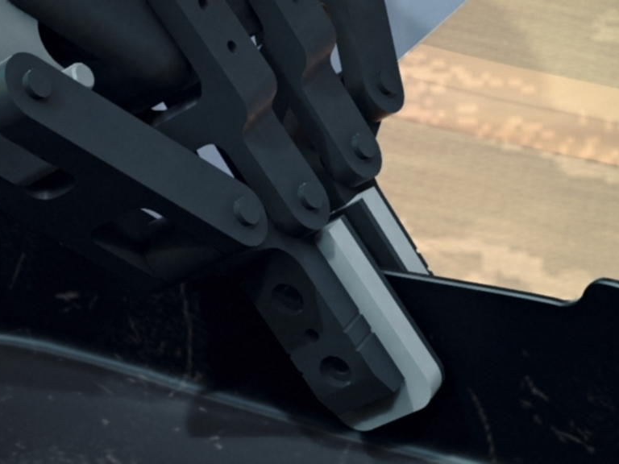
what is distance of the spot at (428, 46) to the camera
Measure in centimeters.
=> 69.8 cm
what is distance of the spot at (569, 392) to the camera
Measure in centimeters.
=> 44.7 cm
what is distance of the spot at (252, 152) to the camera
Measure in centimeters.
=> 43.3 cm
